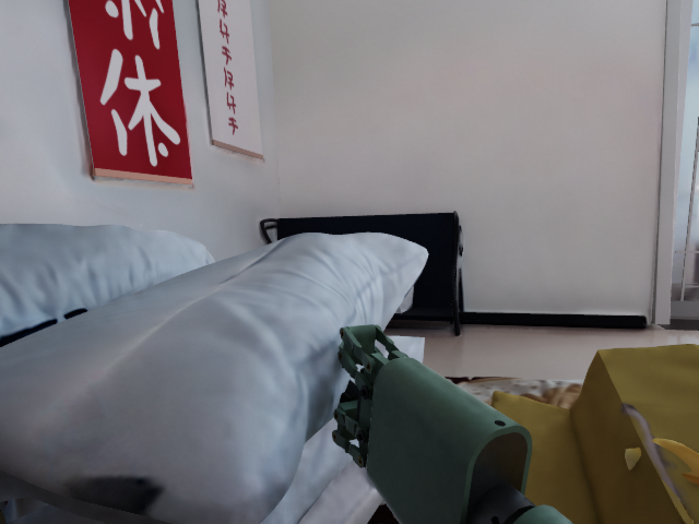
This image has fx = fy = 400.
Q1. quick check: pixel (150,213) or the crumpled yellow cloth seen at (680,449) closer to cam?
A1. the crumpled yellow cloth seen at (680,449)

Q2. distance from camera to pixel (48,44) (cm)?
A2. 114.8 centimetres

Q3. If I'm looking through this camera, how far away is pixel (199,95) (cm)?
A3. 185.8 centimetres

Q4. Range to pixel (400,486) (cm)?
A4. 23.9 centimetres

